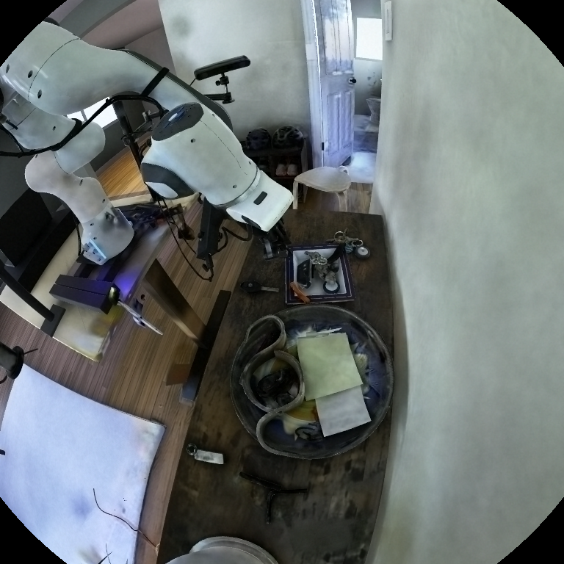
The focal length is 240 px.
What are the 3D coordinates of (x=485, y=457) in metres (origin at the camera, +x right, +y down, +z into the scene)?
(0.164, 0.141, 0.111)

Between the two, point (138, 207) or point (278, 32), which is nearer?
point (138, 207)

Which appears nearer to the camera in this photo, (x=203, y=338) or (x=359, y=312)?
(x=359, y=312)

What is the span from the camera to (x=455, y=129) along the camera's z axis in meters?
0.20

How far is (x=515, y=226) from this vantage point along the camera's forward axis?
12.6 cm

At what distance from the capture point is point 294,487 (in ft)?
0.98

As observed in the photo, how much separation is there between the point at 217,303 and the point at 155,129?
1211 mm

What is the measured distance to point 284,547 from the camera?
8.99 inches

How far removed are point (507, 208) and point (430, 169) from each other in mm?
210

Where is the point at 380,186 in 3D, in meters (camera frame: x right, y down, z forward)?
(0.337, -0.327, 0.751)

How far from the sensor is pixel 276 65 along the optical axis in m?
1.33

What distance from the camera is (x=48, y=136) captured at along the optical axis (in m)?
0.28

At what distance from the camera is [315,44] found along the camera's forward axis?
44.48 inches

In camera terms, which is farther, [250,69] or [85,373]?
[250,69]

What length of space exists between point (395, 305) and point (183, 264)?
1.56 meters

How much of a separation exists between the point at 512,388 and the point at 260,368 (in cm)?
38.7

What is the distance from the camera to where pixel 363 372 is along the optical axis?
396mm
